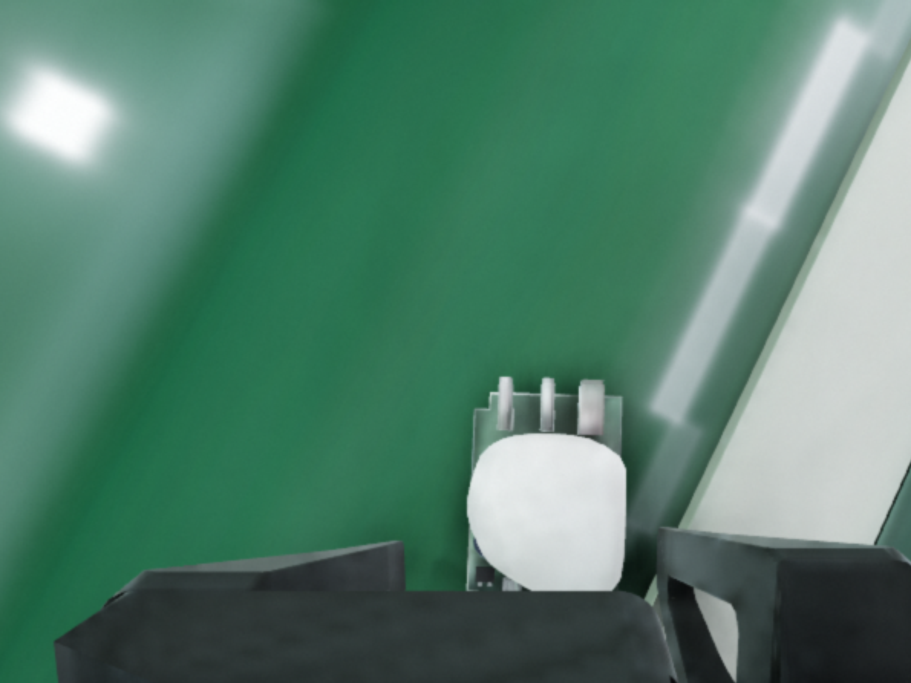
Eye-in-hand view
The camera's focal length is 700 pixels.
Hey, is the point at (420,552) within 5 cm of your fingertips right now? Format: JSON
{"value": true}
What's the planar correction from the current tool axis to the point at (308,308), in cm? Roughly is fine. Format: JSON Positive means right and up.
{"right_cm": -6, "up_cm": 6}
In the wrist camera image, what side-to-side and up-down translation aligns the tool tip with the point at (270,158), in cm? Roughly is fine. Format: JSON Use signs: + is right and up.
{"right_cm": -7, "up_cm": 10}
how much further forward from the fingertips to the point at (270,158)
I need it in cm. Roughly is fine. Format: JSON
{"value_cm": 4}
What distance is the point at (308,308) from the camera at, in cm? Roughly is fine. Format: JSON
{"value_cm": 18}
